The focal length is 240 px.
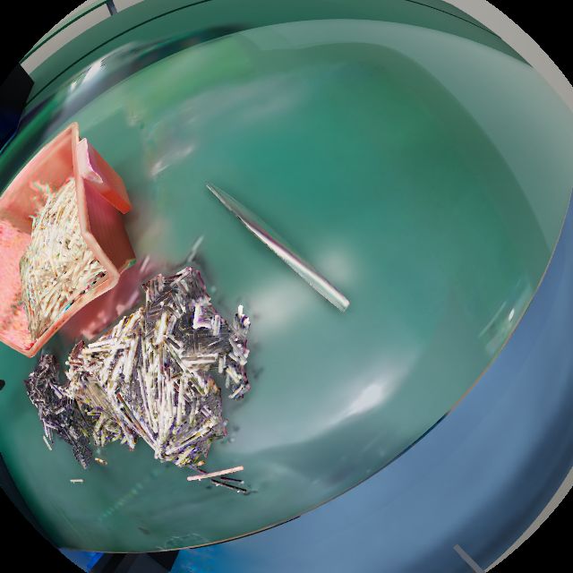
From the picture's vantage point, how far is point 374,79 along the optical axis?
0.185 meters

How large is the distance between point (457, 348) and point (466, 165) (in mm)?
177

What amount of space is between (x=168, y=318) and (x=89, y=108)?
0.305m

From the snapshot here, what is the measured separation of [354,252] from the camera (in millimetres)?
150

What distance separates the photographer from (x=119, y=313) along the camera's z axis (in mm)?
137

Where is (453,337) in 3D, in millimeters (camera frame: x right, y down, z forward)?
(122, 37, 144)

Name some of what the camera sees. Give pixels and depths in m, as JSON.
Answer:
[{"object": "orange container", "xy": [61, 158], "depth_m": 0.103}]

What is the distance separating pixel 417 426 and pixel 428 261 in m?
0.119

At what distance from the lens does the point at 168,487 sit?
0.117m

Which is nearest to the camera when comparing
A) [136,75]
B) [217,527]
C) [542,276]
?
[217,527]

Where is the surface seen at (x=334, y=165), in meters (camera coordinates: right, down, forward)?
(0.035, -0.090, 0.160)

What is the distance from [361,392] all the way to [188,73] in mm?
343

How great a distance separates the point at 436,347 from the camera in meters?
0.142

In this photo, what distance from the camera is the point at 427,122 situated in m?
0.177

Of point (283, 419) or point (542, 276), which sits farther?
point (542, 276)

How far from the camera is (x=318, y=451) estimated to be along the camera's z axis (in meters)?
0.128

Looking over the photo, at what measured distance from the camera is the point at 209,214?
0.150 m

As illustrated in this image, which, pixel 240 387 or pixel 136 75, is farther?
pixel 136 75
